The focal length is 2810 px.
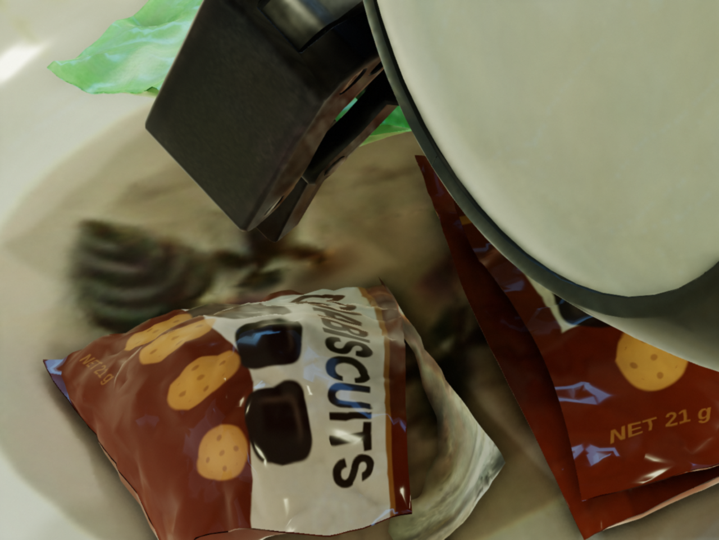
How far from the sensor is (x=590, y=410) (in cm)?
53.0

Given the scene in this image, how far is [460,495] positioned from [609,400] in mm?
35

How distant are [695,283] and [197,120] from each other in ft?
0.771

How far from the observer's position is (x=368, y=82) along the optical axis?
1.550 feet

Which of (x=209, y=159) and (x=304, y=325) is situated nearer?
(x=209, y=159)

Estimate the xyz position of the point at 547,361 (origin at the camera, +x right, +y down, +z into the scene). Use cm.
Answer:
(3.6, 1.8, 54.2)

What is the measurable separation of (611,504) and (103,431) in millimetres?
105

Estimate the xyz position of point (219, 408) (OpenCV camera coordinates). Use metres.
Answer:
(-0.027, 0.026, 0.532)

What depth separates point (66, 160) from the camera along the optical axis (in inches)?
24.92

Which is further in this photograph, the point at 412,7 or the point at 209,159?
the point at 209,159

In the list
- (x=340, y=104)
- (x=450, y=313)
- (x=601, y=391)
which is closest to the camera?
(x=340, y=104)

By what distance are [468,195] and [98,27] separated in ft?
1.229

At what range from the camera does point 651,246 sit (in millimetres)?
261

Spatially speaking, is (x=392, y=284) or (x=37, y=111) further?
(x=37, y=111)

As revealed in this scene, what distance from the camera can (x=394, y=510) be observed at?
51.6 centimetres

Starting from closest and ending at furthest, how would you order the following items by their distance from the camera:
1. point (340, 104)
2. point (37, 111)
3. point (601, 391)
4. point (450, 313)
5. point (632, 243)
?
point (632, 243) < point (340, 104) < point (601, 391) < point (450, 313) < point (37, 111)

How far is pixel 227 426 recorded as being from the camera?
0.529 meters

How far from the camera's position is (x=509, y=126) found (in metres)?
0.266

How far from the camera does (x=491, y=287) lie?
574 mm

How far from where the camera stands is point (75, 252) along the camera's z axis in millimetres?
614

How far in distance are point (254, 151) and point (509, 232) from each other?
19.9 cm

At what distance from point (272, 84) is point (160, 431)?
10.7cm

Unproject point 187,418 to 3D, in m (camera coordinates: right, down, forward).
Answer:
(-0.033, 0.028, 0.538)
